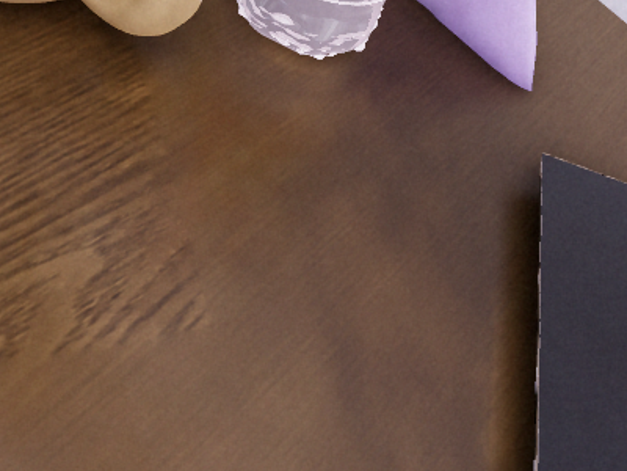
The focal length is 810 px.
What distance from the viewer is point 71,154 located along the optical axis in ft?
0.94

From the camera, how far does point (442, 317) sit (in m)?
0.30

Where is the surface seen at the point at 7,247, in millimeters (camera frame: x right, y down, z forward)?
(-95, 3, 261)

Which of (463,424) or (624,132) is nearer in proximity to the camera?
(463,424)

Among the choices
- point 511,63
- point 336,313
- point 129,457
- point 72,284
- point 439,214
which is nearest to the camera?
point 129,457

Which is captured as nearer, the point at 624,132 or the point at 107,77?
the point at 107,77

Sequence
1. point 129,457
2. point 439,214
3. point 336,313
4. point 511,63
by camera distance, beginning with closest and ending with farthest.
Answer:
point 129,457 → point 336,313 → point 439,214 → point 511,63

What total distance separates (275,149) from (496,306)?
10.5cm

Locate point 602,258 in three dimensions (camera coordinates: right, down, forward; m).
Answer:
(0.117, 0.009, 0.324)

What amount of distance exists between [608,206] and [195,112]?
0.583 ft

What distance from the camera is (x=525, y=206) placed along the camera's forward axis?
1.134 ft

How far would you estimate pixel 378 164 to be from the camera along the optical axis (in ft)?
1.08

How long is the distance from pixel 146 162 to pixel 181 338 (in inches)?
2.67

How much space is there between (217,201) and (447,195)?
3.86 inches

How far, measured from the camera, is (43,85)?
0.971 ft

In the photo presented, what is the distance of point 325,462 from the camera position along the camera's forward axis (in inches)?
10.19

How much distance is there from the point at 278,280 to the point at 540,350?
0.10 m

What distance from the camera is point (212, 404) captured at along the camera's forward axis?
25.7 cm

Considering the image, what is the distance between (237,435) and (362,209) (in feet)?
0.34

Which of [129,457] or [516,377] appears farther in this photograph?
[516,377]

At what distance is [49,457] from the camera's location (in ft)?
0.77

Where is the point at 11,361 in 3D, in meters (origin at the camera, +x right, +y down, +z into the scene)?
(-0.087, 0.036, 0.244)

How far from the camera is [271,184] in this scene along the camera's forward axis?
0.31m
